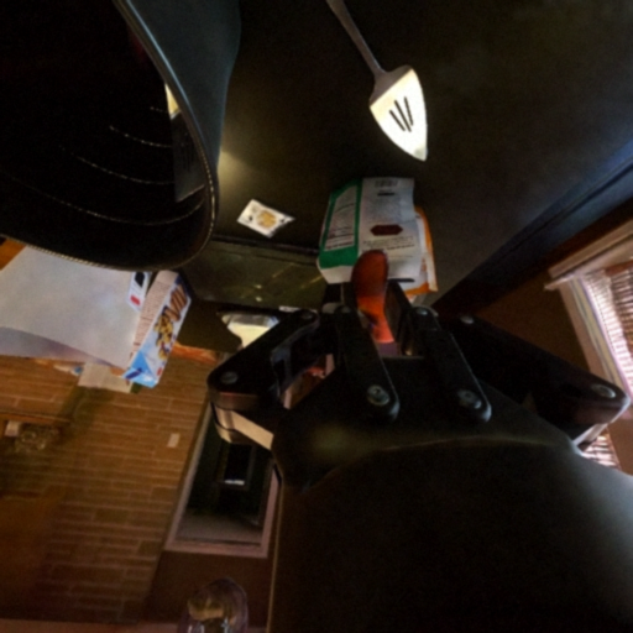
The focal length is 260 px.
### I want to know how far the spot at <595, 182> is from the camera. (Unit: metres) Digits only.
0.714

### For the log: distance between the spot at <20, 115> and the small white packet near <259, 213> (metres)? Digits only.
0.327

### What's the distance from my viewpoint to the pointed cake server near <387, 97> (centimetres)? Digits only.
33.7

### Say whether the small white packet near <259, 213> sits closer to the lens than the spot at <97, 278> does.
Nope

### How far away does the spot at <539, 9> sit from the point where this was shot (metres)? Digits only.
0.263

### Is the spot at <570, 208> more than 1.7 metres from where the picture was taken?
Nope

